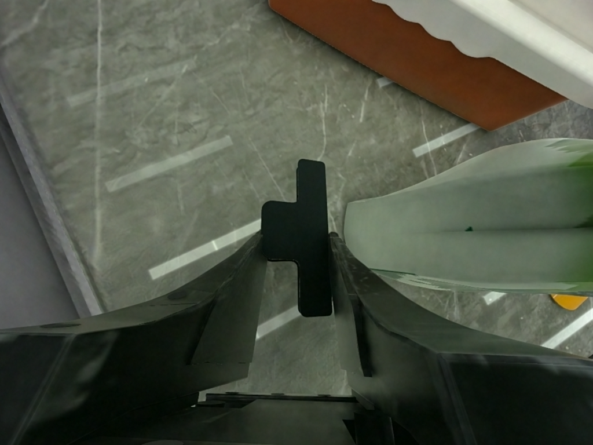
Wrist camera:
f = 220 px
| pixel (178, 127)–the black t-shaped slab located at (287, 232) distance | 18.2 cm |
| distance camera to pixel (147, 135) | 22.5 cm |
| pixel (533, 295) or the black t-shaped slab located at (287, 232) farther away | Pixel (533, 295) |
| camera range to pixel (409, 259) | 15.9 cm |
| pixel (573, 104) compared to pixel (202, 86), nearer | Pixel (202, 86) |
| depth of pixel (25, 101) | 21.4 cm |
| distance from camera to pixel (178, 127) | 23.0 cm |
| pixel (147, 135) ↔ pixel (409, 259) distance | 26.6 cm |
